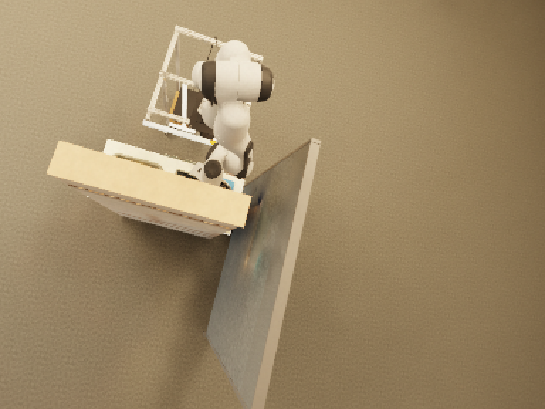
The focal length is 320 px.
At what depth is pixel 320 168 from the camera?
2427mm

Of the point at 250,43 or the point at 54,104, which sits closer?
the point at 54,104

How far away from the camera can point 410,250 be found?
2.542 meters

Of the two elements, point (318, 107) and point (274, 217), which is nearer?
point (274, 217)

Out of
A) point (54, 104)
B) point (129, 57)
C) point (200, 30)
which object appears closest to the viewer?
point (54, 104)

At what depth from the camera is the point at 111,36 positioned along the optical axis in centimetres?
212.6

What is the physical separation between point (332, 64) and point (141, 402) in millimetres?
2764

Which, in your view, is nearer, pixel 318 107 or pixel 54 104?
pixel 54 104

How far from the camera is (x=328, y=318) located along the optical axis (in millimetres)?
2275

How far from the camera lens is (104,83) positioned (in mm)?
2067

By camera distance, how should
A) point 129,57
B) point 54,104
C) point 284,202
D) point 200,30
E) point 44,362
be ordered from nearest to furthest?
1. point 284,202
2. point 44,362
3. point 54,104
4. point 129,57
5. point 200,30

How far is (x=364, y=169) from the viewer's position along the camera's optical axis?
2531 millimetres

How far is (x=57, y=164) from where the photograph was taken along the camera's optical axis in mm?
931

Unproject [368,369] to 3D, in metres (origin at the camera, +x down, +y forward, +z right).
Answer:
(1.176, 2.303, 0.676)

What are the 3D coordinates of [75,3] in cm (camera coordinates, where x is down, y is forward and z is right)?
(-139.7, 208.9, -136.7)

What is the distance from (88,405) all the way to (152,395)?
36.4 centimetres

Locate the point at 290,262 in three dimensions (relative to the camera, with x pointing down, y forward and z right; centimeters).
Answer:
(21.2, 116.7, 6.3)

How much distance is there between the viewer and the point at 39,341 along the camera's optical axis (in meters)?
1.754

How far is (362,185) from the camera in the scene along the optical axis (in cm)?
250.8

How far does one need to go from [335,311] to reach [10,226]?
219.2 centimetres

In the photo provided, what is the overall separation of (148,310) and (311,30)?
2.438 meters

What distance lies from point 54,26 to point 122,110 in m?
0.728

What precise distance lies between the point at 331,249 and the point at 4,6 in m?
2.779
